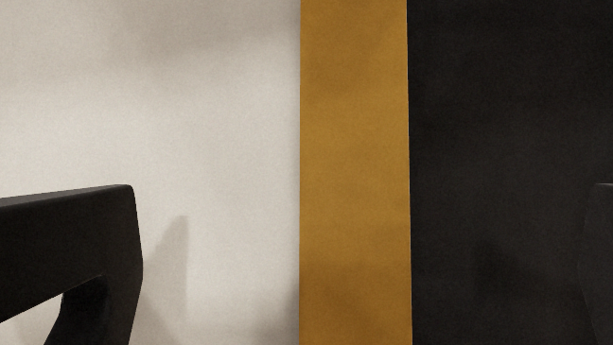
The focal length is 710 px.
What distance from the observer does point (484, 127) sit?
188 millimetres

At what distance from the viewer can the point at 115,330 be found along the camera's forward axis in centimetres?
8.8

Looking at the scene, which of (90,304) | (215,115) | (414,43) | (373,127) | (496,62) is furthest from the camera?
(414,43)

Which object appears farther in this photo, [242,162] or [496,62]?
[496,62]

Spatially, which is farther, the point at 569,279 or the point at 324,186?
the point at 569,279

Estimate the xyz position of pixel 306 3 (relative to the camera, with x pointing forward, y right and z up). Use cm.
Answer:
(11.7, 0.0, 2.8)

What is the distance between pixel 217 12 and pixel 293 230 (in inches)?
1.74

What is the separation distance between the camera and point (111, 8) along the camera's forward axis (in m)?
0.150

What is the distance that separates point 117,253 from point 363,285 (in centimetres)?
3.6

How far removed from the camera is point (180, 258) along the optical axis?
0.129 meters

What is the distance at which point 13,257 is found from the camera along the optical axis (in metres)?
0.062

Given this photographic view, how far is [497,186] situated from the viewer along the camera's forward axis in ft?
0.601

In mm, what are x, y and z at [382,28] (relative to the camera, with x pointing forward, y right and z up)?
(110, 12, 22)

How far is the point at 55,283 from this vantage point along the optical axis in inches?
2.78

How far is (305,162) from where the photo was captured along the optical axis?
0.113 metres

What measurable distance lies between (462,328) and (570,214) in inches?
1.73

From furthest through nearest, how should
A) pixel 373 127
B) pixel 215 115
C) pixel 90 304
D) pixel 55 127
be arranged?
1. pixel 55 127
2. pixel 215 115
3. pixel 373 127
4. pixel 90 304

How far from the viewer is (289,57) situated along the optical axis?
121 mm

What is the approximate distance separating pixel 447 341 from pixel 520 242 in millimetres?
36

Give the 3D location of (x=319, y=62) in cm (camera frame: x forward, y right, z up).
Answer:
(11.4, 0.2, 1.7)

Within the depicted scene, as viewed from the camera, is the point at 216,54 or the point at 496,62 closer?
the point at 216,54

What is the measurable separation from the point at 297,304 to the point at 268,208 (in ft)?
0.056

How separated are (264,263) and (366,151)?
0.026 metres
